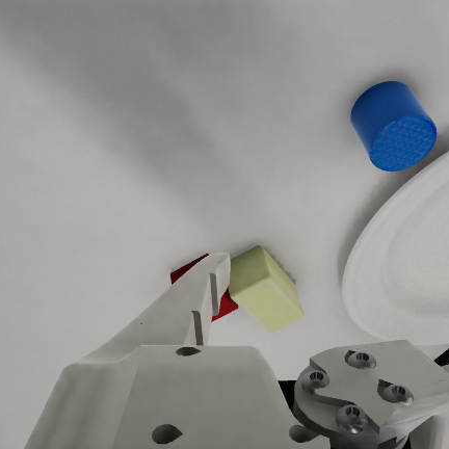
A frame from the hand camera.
range to the pale yellow block @ <264, 300> from gripper tips: 83 millimeters
vertical end effector jog to the blue block @ <396, 149> in wrist frame: 20 millimeters up
pixel <436, 5> alignment move from the gripper axis: 53 millimeters to the right, then 68 millimeters up
fingertip approach offset of the blue block @ <396, 149>: 45 millimeters
forward gap from the fingertips along the tool axis to pixel <436, 5>: 54 millimeters
pixel <97, 219> distance from lens: 231 millimeters
